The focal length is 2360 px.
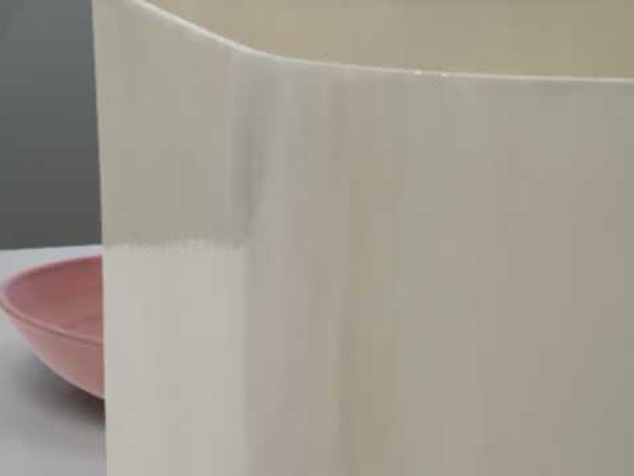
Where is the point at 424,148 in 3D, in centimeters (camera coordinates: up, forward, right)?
(1.1, 30.1, 1.4)

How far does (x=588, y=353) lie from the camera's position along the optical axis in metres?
0.310

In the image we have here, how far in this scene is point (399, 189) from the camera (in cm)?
30.3

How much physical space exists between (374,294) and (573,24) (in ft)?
0.839

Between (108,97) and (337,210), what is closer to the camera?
(337,210)

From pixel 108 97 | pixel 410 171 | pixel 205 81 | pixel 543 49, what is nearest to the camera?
pixel 410 171

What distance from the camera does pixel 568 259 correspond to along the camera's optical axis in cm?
30.6

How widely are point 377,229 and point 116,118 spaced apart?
0.166 metres

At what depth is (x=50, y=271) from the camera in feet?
2.529

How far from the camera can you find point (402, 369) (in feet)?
1.012

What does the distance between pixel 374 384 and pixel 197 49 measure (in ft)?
0.235

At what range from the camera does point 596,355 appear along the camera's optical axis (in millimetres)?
310

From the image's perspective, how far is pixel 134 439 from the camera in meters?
0.462

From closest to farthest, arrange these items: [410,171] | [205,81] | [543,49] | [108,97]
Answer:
1. [410,171]
2. [205,81]
3. [108,97]
4. [543,49]

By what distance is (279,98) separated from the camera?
0.312 metres

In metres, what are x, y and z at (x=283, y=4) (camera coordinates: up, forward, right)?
(0.053, 0.537, -0.008)

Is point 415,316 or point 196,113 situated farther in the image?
point 196,113

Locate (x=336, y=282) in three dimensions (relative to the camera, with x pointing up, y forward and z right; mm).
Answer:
(-6, 310, 3)

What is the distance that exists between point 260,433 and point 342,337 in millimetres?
23

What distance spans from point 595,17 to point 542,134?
256 millimetres

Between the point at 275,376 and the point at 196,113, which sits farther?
the point at 196,113

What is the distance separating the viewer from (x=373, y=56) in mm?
541
